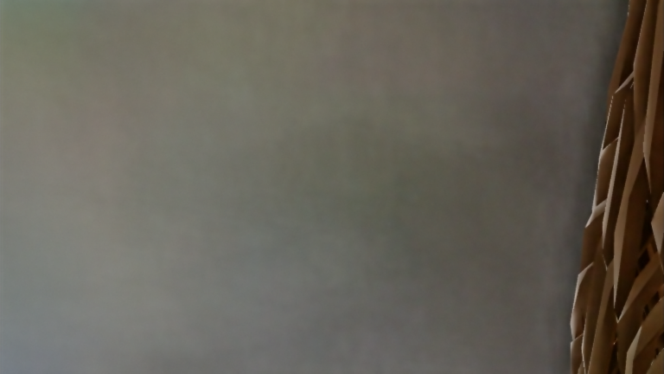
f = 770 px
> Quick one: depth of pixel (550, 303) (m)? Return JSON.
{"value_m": 0.150}
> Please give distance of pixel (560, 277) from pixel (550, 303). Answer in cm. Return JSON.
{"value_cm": 0.6}
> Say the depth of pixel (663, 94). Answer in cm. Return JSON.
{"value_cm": 9.1}
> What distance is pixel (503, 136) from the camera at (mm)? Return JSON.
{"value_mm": 126}
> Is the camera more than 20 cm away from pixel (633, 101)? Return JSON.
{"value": false}
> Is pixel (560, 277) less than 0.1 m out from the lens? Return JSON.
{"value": false}
